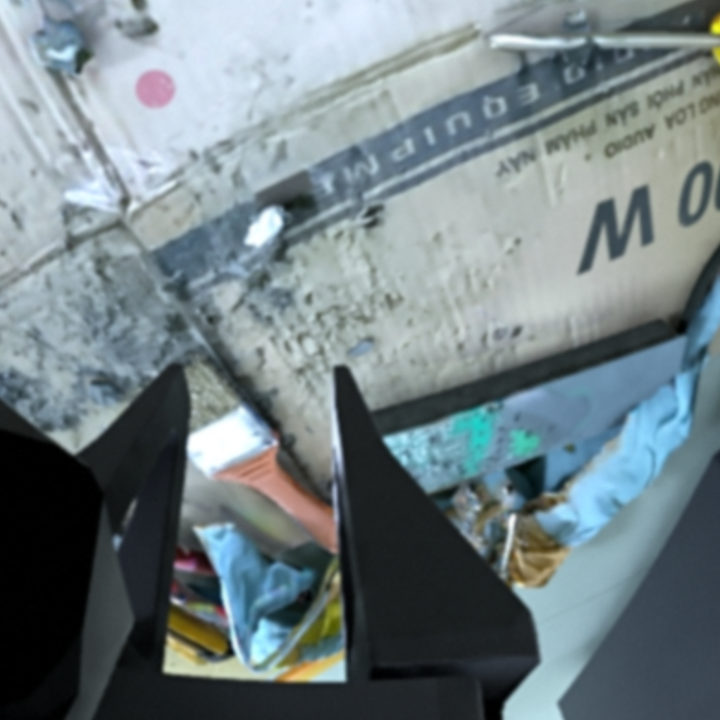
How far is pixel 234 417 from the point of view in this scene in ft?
0.84

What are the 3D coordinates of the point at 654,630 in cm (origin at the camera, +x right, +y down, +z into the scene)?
(22.9, 21.9, 41.8)

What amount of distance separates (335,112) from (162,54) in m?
0.06

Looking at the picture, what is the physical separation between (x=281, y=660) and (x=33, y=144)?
0.28 m

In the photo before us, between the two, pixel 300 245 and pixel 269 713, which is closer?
pixel 269 713

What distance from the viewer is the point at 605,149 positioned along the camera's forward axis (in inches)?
8.57

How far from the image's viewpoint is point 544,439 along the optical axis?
0.29 metres

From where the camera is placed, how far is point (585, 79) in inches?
7.75

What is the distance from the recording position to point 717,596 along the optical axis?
33.5 cm

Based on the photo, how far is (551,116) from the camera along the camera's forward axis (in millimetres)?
204

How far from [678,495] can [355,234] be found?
1.223ft

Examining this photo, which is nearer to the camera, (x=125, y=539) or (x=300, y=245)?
(x=125, y=539)

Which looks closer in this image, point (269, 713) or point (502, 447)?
point (269, 713)

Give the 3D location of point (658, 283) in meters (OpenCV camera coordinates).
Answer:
(0.144, -0.032, 0.271)

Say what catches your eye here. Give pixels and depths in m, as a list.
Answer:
- orange handled paint brush (213, 450): 0.267 m
- long grey green slab (522, 401): 0.268 m
- black cable (706, 272): 0.268 m

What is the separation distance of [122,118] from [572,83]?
0.515 ft

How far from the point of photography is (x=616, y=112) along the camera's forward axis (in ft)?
0.68

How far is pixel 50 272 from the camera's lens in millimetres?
204
